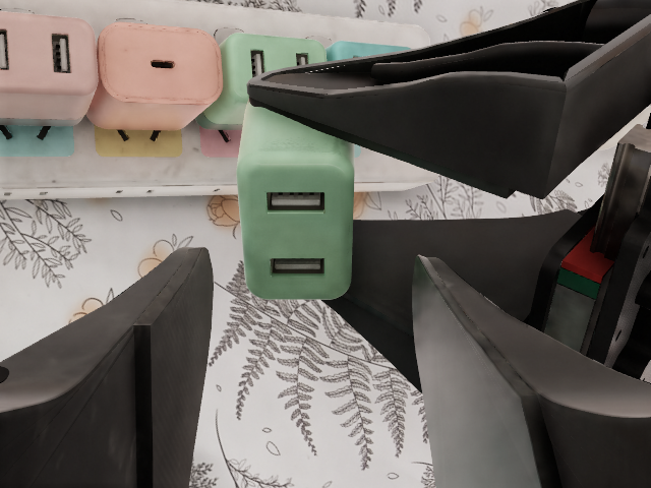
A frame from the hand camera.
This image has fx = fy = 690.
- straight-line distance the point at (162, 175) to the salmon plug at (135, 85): 0.05 metres
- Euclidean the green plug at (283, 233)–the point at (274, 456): 0.19 metres
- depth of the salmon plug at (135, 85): 0.23 metres
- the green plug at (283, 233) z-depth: 0.16 metres
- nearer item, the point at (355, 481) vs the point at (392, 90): the point at (392, 90)
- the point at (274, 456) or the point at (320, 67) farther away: the point at (274, 456)
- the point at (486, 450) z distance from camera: 0.09 metres
